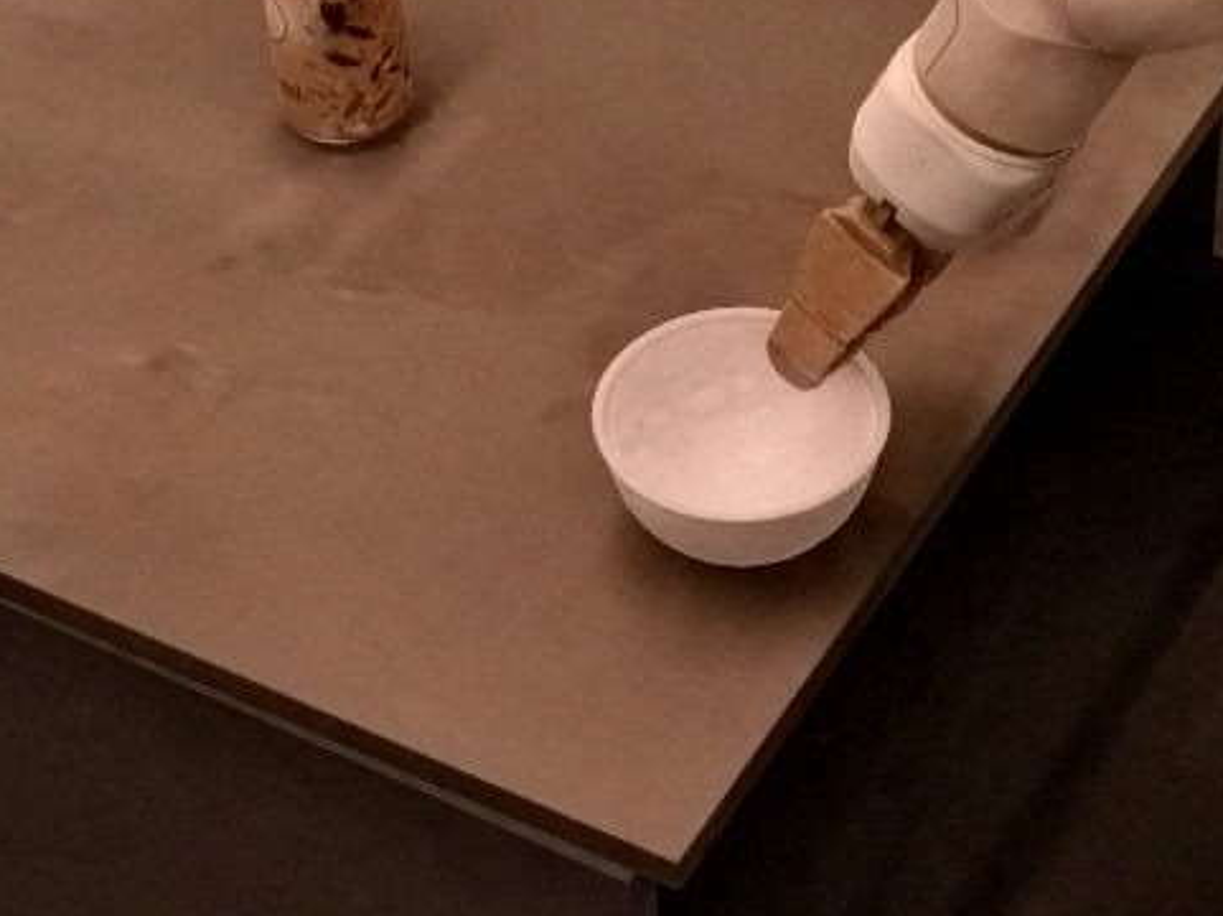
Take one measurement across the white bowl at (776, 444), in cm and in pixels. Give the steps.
Physical span ~ 12.5 cm
Opposite edges: (607, 370), (861, 497)
Apparent span = sqrt((861 - 607)**2 + (497 - 370)**2) = 284 px
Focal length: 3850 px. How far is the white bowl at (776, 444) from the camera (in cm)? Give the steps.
Distance = focal length * physical span / apparent span = 3850 * 12.5 / 284 = 169.5 cm
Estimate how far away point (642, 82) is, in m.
1.910
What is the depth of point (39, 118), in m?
1.908
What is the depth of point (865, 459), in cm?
161.2
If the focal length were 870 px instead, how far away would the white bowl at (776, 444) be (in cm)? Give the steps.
Distance = focal length * physical span / apparent span = 870 * 12.5 / 284 = 38.3 cm
